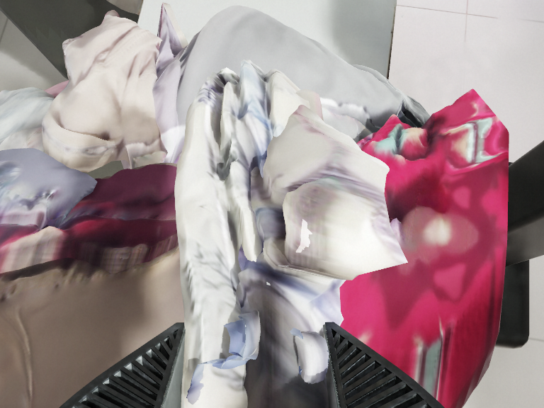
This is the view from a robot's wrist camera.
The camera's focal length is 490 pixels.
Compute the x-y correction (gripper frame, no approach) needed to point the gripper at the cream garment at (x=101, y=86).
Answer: Left: 11.5 centimetres; up: 5.4 centimetres
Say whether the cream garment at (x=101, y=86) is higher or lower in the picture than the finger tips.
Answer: Higher
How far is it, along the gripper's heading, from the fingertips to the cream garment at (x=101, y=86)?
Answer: Around 22.9 centimetres
